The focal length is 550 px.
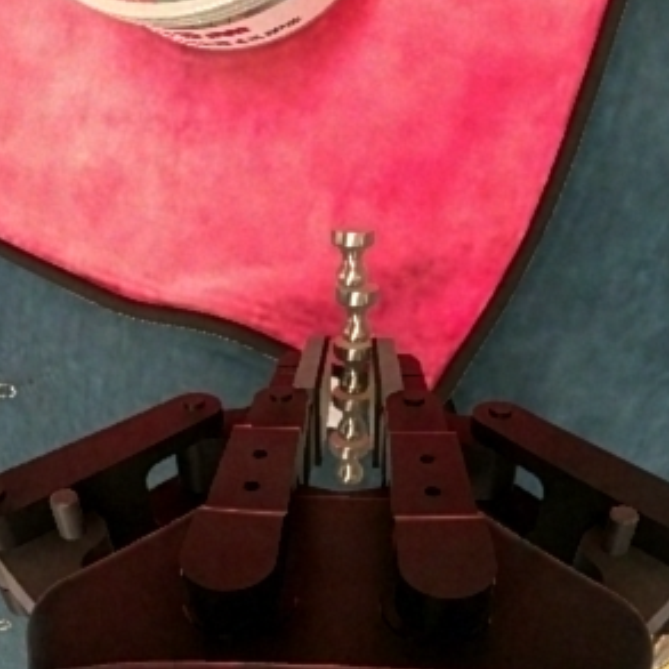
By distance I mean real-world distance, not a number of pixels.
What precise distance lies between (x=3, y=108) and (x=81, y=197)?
57 millimetres

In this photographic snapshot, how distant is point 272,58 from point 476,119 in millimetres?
79

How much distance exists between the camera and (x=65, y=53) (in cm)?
18.3

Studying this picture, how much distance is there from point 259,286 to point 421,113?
0.090 meters

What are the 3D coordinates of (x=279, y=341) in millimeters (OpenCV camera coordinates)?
(-22, 3, 218)

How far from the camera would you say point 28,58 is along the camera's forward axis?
0.184 metres

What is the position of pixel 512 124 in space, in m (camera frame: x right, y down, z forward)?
(0.066, -0.077, 0.183)

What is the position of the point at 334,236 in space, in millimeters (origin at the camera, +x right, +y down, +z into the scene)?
(0, -26, 141)

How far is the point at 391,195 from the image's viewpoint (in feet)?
0.640

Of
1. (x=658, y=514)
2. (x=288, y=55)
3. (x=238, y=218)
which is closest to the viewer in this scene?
(x=658, y=514)

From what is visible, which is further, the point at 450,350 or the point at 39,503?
the point at 450,350

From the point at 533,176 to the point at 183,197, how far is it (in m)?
0.134

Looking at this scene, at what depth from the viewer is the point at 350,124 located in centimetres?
18.7

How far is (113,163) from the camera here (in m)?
0.198

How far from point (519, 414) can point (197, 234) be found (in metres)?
0.143

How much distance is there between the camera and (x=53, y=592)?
63 millimetres

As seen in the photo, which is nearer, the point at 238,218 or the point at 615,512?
the point at 615,512

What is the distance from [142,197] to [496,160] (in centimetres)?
13.8

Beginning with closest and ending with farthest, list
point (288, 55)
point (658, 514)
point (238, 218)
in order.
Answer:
point (658, 514) < point (288, 55) < point (238, 218)

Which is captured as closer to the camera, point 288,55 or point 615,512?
point 615,512

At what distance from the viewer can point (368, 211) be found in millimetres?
197

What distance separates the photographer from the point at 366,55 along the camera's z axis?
17.8 centimetres

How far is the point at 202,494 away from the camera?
0.116 metres
